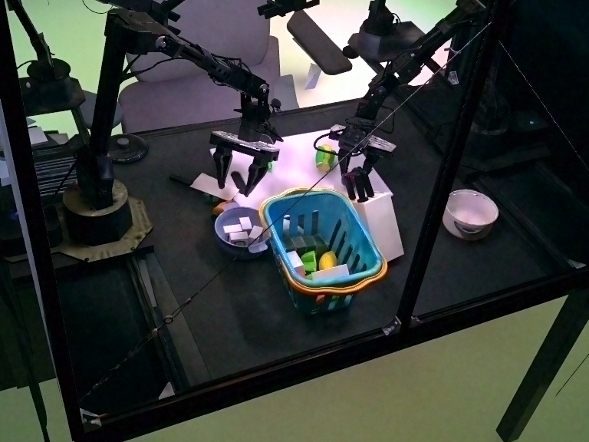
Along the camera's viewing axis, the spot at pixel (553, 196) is 1.70 m out.
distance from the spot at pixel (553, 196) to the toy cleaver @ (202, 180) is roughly 0.84 m
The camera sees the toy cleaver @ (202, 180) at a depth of 1.61 m.
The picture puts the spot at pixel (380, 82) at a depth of 1.51 m.
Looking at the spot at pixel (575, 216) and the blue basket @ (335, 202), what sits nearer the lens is the blue basket @ (335, 202).
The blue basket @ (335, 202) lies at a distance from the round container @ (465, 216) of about 0.36 m.
